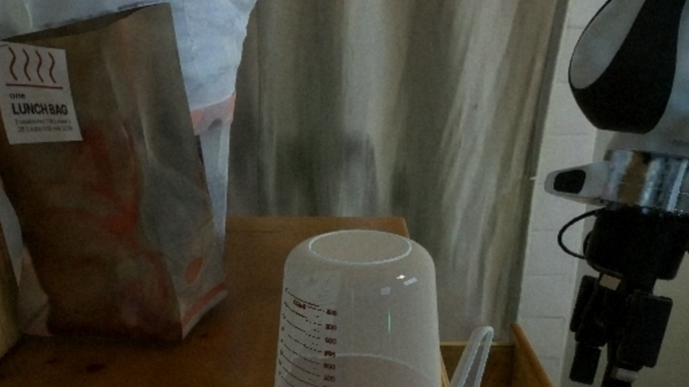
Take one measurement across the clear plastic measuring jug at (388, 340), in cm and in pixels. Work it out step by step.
Actual size ≈ 14.4 cm
Edges: (278, 330), (488, 350)
Size in the image = √((488 − 278)² + (350 − 330)²) = 211 px
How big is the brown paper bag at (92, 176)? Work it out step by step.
Actual size ≈ 27.8 cm
Edges: (60, 26), (128, 337)
Size in the image = √((128 − 60)² + (337 − 26)²) = 318 px
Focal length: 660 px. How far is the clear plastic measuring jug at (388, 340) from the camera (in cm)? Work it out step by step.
Depth = focal length × actual size ÷ size in the image = 660 × 14.4 ÷ 211 = 45.0 cm
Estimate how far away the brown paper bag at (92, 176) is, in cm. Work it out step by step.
Depth = focal length × actual size ÷ size in the image = 660 × 27.8 ÷ 318 = 57.7 cm
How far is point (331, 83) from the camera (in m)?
1.30
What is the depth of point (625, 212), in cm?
57.5
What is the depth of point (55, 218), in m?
0.57
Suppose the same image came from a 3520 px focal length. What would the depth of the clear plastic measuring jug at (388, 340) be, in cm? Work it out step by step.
Depth = focal length × actual size ÷ size in the image = 3520 × 14.4 ÷ 211 = 240.2 cm
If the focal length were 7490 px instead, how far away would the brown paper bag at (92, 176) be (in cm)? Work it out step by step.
Depth = focal length × actual size ÷ size in the image = 7490 × 27.8 ÷ 318 = 654.8 cm
